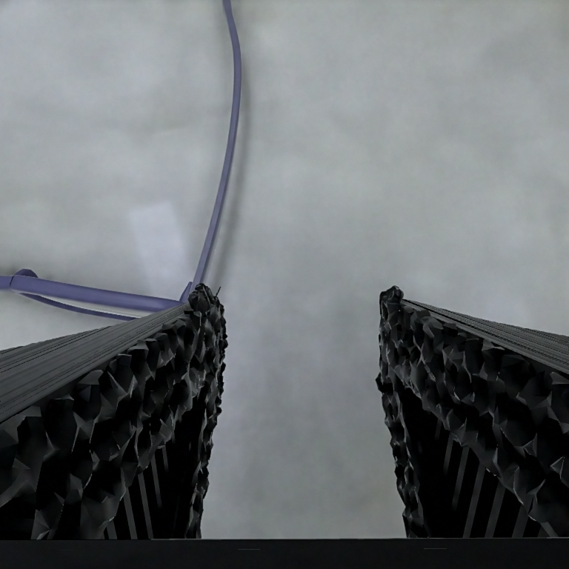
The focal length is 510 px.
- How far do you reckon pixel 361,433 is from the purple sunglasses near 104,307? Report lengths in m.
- 0.111 metres
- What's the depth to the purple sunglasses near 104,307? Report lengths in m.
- 0.180 metres
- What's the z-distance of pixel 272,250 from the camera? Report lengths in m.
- 0.213 metres
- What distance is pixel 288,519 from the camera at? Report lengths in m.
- 0.199 metres
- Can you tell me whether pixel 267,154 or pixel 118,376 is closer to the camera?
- pixel 118,376
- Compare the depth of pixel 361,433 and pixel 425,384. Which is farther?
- pixel 361,433
